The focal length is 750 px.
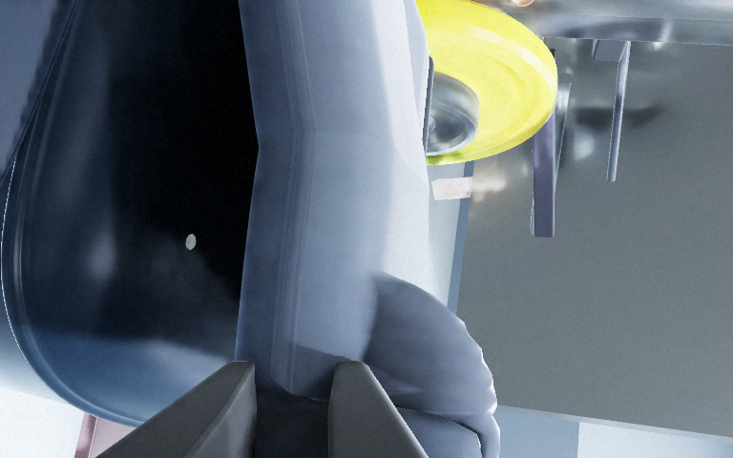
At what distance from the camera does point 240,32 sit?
0.483ft

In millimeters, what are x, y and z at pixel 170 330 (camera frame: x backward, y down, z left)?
(-139, 19, 36)

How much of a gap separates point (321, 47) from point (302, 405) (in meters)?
0.038

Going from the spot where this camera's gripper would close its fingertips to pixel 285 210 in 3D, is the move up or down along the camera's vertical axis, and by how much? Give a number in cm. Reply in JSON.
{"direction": "up", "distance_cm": 2.2}

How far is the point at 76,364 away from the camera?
126mm

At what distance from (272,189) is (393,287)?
0.017 metres

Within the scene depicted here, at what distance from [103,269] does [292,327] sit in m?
0.057

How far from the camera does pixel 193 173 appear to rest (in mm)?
135

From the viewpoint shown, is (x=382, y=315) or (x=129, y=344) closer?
(x=382, y=315)

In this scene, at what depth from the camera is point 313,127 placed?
7.9 centimetres

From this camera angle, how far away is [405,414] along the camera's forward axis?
7.6 cm

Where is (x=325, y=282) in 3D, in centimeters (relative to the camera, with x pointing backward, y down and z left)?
(-7.7, 0.6, 0.4)

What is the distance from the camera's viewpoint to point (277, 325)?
0.077 metres

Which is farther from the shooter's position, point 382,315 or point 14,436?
point 14,436

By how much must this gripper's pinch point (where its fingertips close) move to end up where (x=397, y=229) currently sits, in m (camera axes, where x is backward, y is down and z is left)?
(-0.009, -0.020, -0.011)

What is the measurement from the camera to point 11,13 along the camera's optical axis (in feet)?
0.260

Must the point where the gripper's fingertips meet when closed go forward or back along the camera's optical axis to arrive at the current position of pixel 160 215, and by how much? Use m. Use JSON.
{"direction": "forward", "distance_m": 0.046}

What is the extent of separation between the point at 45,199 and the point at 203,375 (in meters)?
0.059

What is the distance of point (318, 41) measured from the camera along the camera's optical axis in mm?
81

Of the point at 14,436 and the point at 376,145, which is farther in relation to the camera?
the point at 14,436

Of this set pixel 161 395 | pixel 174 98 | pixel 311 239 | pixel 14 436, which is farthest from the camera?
pixel 14 436

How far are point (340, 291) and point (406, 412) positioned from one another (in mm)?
14

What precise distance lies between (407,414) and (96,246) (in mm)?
66

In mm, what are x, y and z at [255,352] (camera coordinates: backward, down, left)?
(-78, 13, 12)

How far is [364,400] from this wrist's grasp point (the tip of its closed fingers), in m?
0.020

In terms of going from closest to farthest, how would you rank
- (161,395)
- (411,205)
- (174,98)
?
(411,205) < (174,98) < (161,395)

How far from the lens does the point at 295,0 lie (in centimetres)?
8.1
